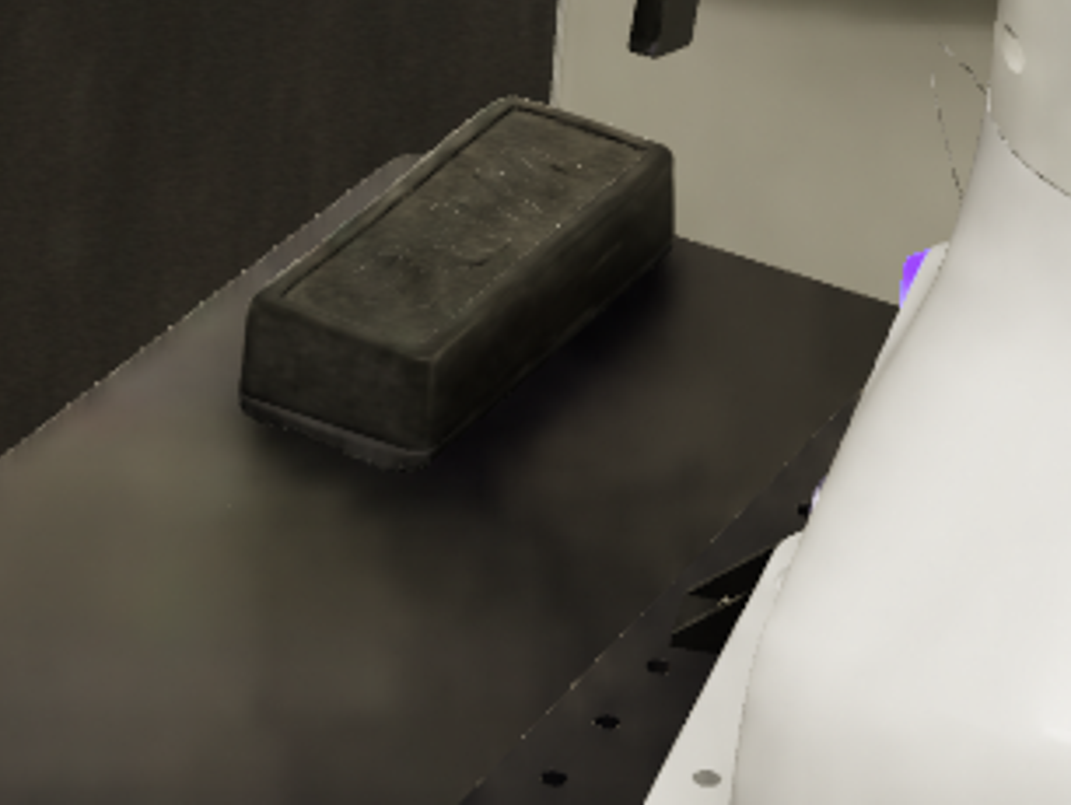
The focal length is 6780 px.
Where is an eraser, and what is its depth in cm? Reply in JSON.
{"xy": [453, 236], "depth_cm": 158.7}
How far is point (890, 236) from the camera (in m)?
2.099
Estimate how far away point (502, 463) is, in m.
1.555
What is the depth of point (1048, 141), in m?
1.297
